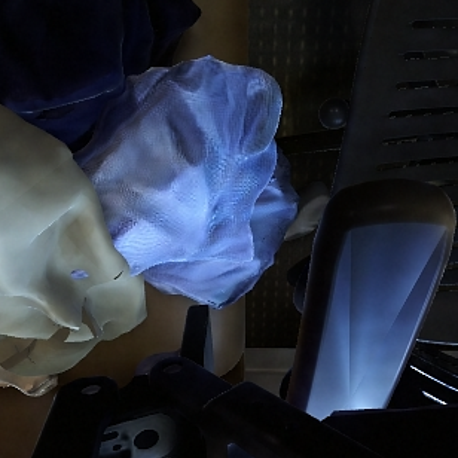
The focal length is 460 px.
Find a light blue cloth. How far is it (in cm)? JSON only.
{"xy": [147, 146], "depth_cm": 39.6}
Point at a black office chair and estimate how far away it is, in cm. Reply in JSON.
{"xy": [403, 229], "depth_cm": 16.1}
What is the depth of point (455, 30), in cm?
42.0
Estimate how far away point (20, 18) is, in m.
0.32
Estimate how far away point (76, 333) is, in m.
0.44
